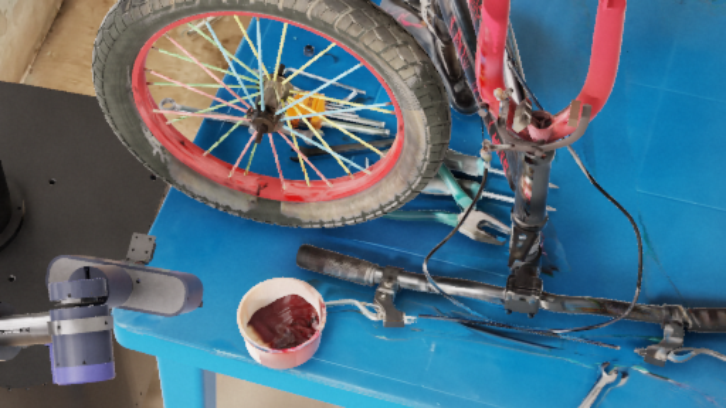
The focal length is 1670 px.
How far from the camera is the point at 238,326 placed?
6.583ft

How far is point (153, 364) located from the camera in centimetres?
277.4

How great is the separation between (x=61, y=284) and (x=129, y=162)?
3.418ft

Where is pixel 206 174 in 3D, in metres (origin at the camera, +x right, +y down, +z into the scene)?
(-0.198, -0.037, 2.114)

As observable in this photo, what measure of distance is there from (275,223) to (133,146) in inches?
8.20

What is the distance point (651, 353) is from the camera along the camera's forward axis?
2008mm

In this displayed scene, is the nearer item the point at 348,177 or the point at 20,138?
the point at 348,177

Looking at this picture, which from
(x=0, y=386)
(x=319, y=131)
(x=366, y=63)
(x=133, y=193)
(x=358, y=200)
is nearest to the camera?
(x=366, y=63)

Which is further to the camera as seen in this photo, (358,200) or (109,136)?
(109,136)

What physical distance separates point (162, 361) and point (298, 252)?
9.65 inches

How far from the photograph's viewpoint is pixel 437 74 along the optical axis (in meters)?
1.91

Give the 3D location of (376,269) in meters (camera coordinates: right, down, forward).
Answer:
(0.017, 0.082, 2.085)

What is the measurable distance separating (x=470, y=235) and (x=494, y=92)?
14.80 inches

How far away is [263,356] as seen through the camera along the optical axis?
2.01m

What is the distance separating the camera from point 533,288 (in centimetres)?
203.6

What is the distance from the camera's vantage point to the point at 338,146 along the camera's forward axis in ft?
7.36

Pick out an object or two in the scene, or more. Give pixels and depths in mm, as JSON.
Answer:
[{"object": "silver wrench", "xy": [601, 377], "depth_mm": 2014}, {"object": "bicycle wheel", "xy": [394, 189], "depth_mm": 2039}]

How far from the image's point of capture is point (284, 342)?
6.672ft
